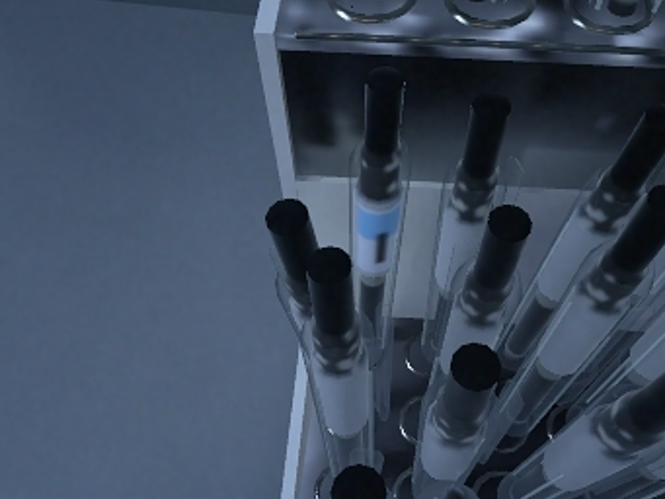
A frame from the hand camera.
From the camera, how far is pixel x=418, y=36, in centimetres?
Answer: Approximately 9.6 centimetres.
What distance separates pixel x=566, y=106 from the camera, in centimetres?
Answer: Approximately 10.6 centimetres.
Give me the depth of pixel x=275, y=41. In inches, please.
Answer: Approximately 3.9 inches.
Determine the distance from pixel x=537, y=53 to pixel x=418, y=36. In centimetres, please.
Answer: Approximately 1.9 centimetres.
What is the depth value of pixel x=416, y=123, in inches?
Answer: Approximately 4.5 inches.
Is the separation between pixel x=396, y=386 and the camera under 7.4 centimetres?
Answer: No.
